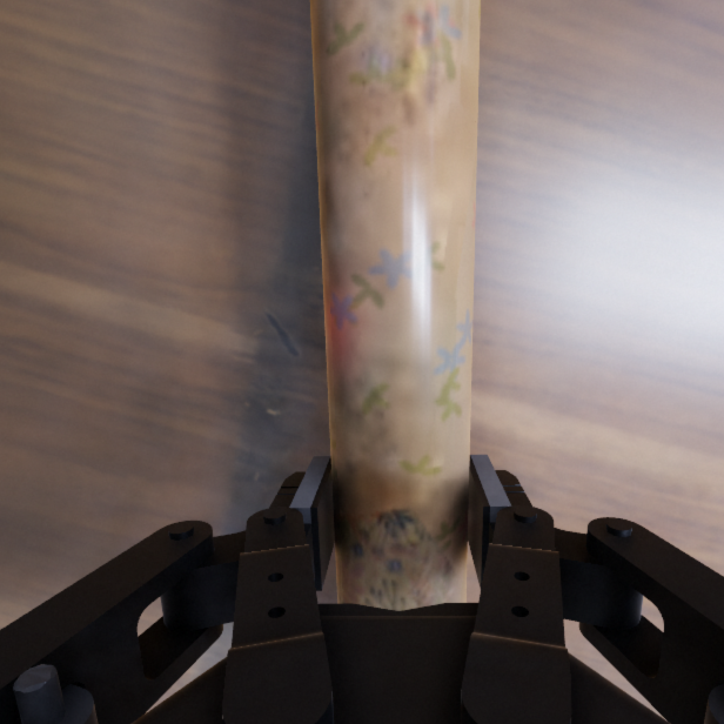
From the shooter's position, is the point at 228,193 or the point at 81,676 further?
the point at 228,193

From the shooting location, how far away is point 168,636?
0.107 m

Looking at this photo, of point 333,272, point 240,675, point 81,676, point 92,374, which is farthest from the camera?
point 92,374

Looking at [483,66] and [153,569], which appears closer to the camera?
[153,569]

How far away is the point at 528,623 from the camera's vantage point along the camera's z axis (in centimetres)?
7.0

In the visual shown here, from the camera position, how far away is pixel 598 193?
6.91 inches

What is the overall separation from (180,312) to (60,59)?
8.5cm

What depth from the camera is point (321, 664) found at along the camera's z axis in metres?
0.061

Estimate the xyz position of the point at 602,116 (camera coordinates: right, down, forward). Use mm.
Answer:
(78, -79, 171)

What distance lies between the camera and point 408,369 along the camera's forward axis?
0.119m

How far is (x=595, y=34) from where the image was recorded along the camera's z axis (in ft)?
0.550

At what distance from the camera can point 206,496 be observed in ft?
0.672

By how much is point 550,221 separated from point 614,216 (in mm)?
21

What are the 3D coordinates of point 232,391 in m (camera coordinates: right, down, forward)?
(-0.047, 0.011, 0.197)

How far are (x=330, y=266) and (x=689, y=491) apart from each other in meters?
0.165

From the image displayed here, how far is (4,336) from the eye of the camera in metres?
0.199
